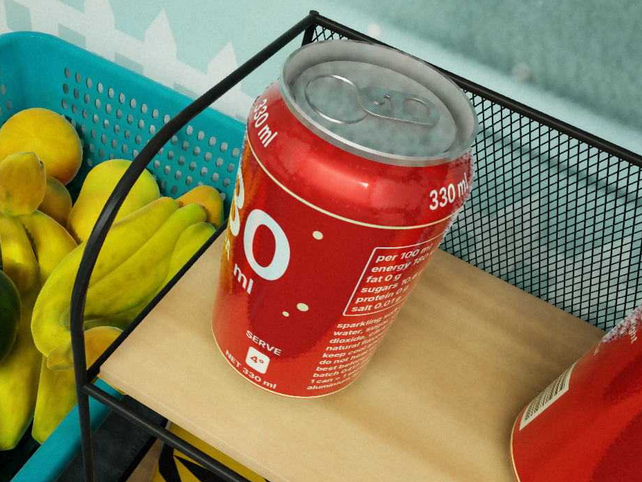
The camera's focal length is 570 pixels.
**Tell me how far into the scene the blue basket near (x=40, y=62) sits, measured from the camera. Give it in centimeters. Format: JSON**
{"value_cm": 45.3}

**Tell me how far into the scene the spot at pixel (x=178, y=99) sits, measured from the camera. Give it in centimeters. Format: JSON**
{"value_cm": 43.3}

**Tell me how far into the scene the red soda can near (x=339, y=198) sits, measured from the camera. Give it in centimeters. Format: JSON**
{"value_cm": 13.9}

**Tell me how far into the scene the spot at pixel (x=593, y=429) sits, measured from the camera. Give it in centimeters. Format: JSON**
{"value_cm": 17.4}

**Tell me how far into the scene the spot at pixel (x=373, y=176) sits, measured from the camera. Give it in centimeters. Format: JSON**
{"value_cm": 13.8}

